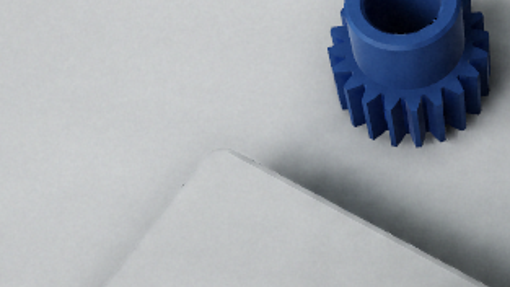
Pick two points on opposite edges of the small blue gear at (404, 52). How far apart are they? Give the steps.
Actual size ~ 2.3 cm
Endpoints: (327, 52), (490, 52)
Size in pixels = 490 - 327 = 163 px
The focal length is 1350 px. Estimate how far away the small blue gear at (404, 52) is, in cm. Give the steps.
Distance = focal length * actual size / size in pixels = 1350 * 2.3 / 163 = 19.0 cm
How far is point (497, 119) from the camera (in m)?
0.19
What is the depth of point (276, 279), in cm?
16.7
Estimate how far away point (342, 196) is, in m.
0.19
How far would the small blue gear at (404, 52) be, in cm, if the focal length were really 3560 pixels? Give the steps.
Distance = focal length * actual size / size in pixels = 3560 * 2.3 / 163 = 50.2 cm
